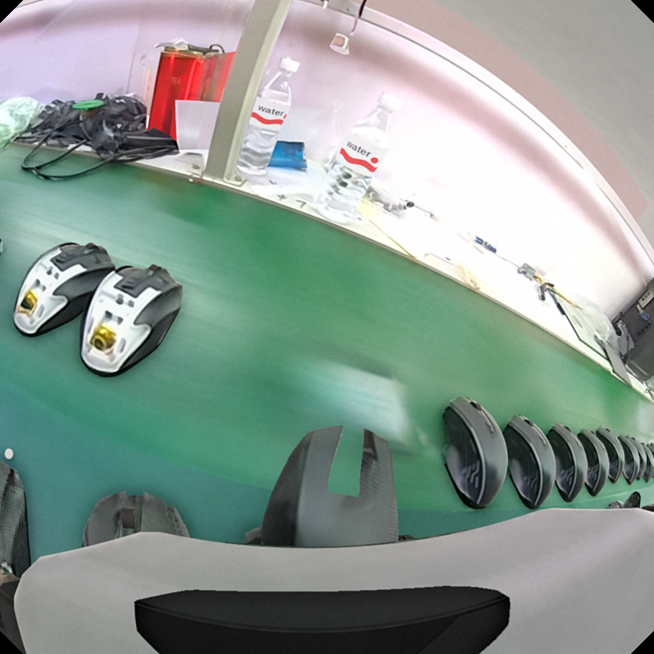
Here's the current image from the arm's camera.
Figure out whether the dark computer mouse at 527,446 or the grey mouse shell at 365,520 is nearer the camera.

grey mouse shell

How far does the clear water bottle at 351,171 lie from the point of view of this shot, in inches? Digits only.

16.5

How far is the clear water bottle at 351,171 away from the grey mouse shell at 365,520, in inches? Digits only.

17.4

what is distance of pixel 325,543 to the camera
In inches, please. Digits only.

3.9

